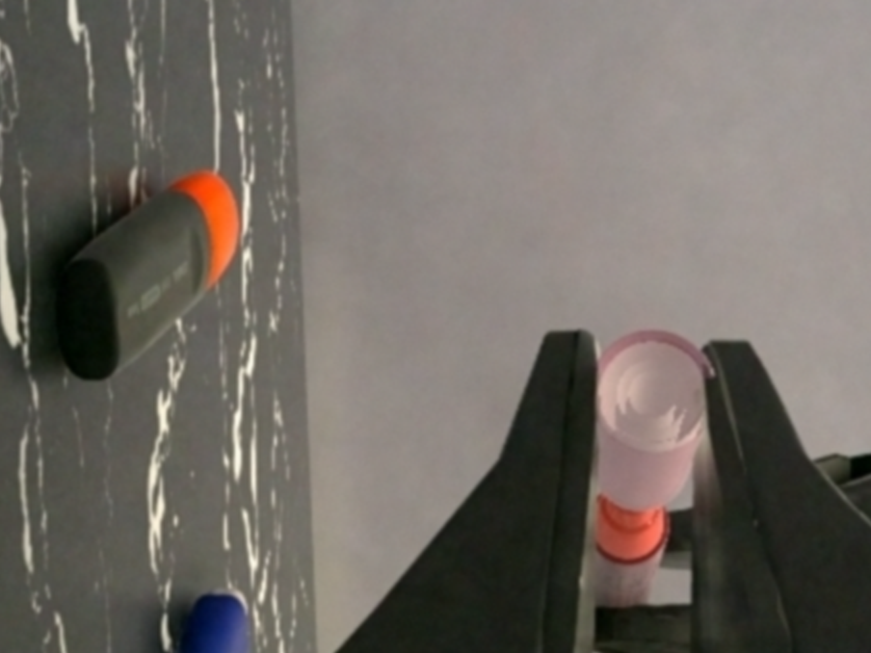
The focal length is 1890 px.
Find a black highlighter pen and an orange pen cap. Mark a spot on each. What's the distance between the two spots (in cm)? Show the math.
Black highlighter pen: pixel (165, 244), depth ≈ 39.5 cm
Orange pen cap: pixel (221, 242), depth ≈ 44.0 cm
Difference across the image ≈ 0.5 cm
Depth difference = 44.0 - 39.5 = 4.5 cm
Straight-line distance = √(difference across the image² + depth difference²) = √(0.5² + 4.5²) = 4.5 cm
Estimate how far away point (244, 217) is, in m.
0.568
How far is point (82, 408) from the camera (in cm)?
38.2
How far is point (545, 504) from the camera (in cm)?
16.5
